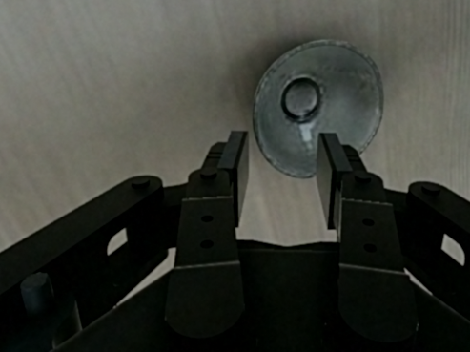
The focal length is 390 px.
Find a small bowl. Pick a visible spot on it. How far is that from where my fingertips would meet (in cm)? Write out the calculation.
Where the fingertips would meet: pixel (283, 160), depth ≈ 15.4 cm
Small bowl: pixel (317, 95), depth ≈ 22.1 cm
Ahead = object depth - fingertip depth = 22.1 - 15.4 = 6.7 cm
Right of the fingertips ≈ 2.1 cm
Down from the fingertips ≈ -3.1 cm
Distance = √(ahead² + right² + down²) = √(6.7² + 2.1² + (-3.1)²) = 7.7 cm
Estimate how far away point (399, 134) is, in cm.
26.3
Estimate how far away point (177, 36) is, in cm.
19.1
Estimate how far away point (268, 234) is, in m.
0.252
